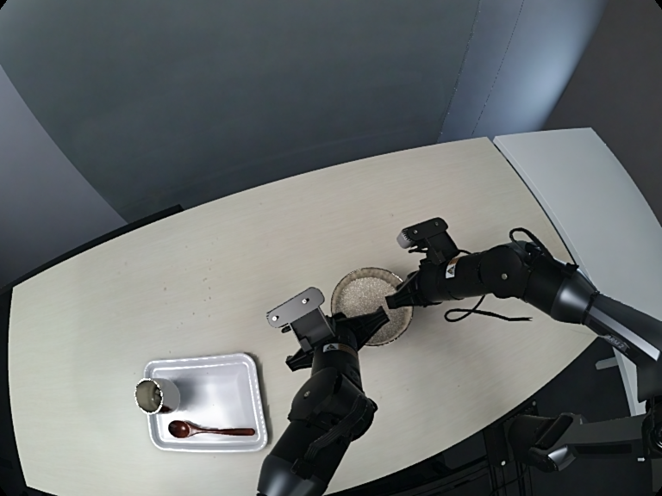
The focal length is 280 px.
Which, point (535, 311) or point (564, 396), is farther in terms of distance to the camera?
point (564, 396)

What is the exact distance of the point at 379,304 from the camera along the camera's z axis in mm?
496

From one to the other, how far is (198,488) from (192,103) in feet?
3.139

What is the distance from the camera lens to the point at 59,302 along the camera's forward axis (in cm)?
53.9

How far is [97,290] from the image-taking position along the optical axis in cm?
56.1

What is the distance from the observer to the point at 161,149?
75.6cm

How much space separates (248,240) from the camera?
622 millimetres

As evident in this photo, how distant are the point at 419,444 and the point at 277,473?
0.388 meters

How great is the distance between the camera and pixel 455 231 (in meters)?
0.629

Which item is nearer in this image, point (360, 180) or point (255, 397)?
point (255, 397)

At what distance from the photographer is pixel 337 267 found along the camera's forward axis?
0.591 metres

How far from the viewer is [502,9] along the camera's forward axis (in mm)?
827

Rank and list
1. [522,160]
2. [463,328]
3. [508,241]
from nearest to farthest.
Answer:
[463,328] < [508,241] < [522,160]

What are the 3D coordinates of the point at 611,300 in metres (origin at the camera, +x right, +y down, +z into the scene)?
(0.262, 0.049, 0.166)

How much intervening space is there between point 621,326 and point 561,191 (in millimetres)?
765

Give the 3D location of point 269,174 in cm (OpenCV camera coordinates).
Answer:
(-23.9, -28.6, 104.8)

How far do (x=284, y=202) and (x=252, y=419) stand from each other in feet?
1.598
